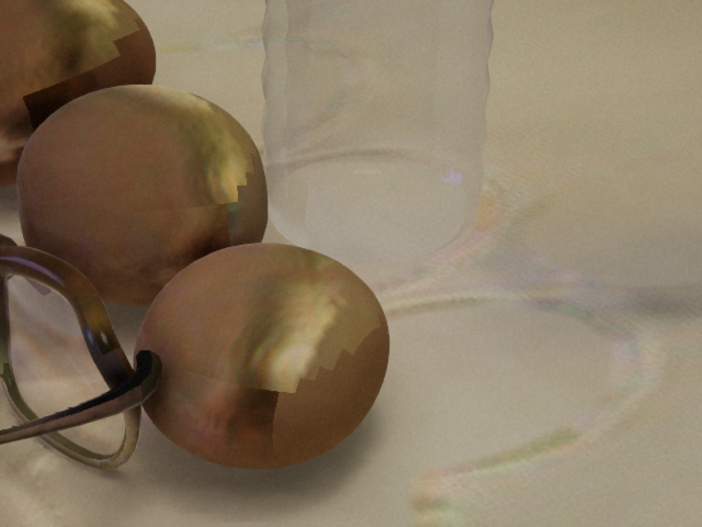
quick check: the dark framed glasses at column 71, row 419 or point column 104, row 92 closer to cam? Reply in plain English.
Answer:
Between point column 104, row 92 and the dark framed glasses at column 71, row 419, the nearer to the camera turns out to be the dark framed glasses at column 71, row 419.
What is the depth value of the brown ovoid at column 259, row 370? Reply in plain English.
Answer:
The estimated depth of the brown ovoid at column 259, row 370 from the camera is 0.540 m.
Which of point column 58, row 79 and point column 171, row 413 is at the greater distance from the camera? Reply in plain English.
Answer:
Comparing point column 171, row 413 and point column 58, row 79, the more distant object is point column 58, row 79.
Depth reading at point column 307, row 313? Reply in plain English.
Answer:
Point column 307, row 313 sits 0.548 m from the camera.
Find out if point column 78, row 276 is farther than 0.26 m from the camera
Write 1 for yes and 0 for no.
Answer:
1
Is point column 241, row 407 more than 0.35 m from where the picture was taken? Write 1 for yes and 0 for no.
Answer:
1
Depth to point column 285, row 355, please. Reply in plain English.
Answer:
The camera is separated from point column 285, row 355 by 0.542 m.
